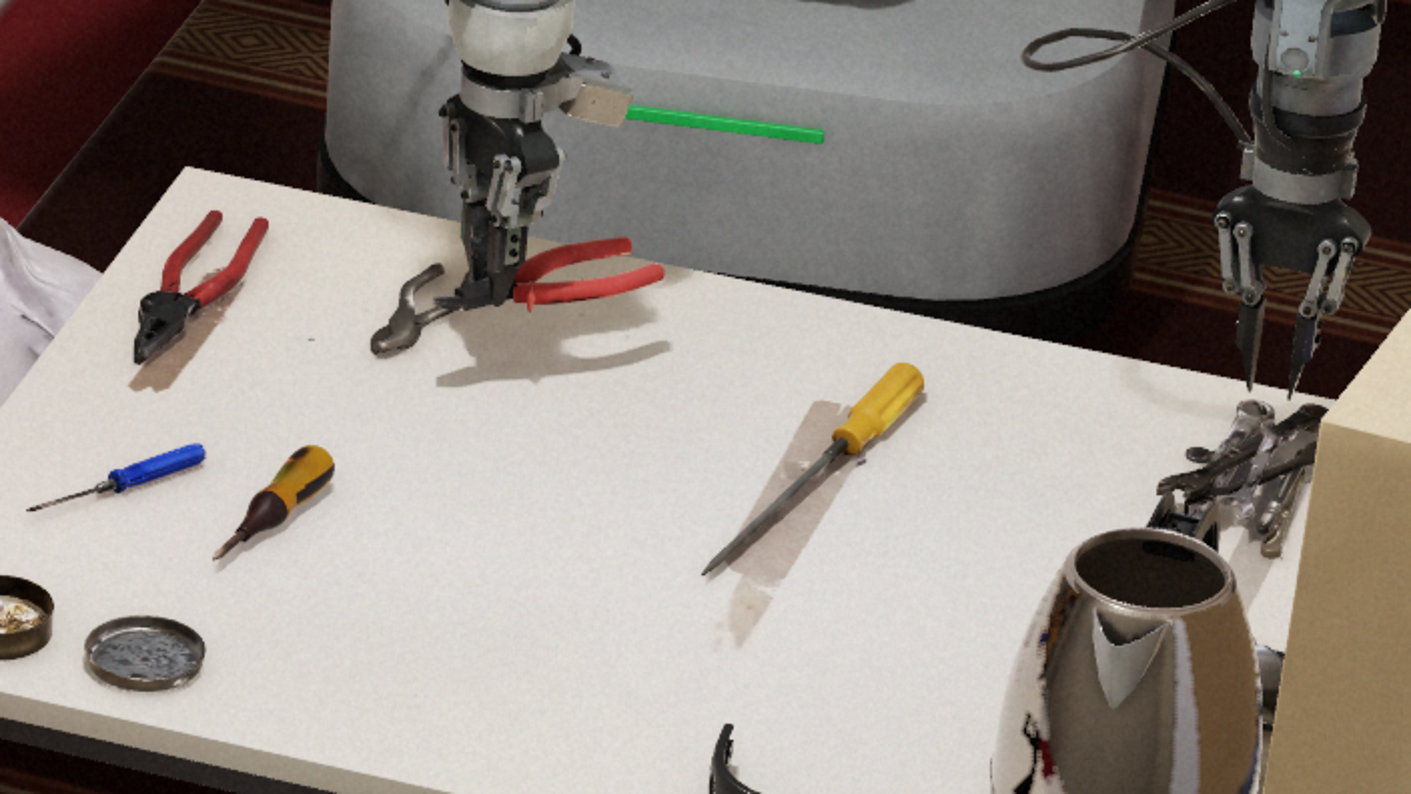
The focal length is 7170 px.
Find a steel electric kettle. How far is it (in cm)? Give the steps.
Position in the image: (1113, 628)
Edges: (1020, 645), (1254, 645)
Size in the image = 1254 - 1020 = 234 px
Real size ~ 13.0 cm
Depth = focal length * real size / size in the image = 7170 * 13.0 / 234 = 398.3 cm
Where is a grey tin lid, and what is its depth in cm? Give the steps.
Position in the image: (121, 640)
Edges: (84, 653), (206, 653)
Size in the image = 206 - 84 = 122 px
Real size ~ 7.1 cm
Depth = focal length * real size / size in the image = 7170 * 7.1 / 122 = 417.3 cm
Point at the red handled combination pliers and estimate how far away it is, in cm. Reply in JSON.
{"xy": [159, 323], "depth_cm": 449.2}
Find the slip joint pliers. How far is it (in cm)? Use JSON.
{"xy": [403, 335], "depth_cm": 449.0}
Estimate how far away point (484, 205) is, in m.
4.411
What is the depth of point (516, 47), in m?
4.305
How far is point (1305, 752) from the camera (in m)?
3.932
